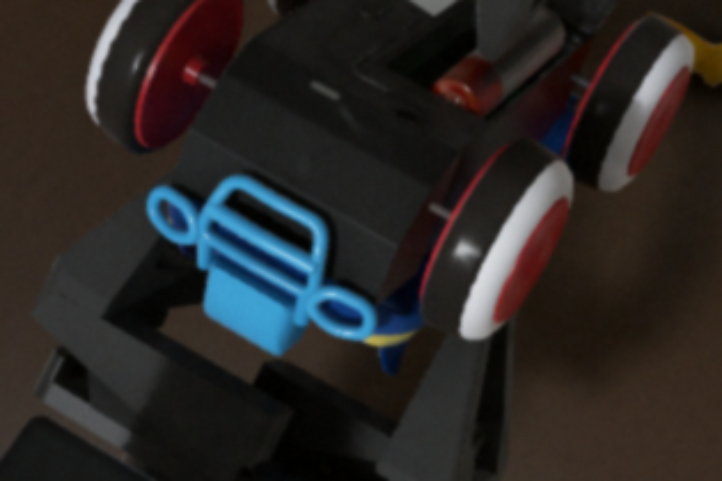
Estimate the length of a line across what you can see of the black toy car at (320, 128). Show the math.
Physical size ≈ 14.5 cm
Opposite edges: (101, 128), (666, 128)
Apparent size = 666 − 101 = 565 px
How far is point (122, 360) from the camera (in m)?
0.484
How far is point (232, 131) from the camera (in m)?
0.437
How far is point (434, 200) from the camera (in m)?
0.434
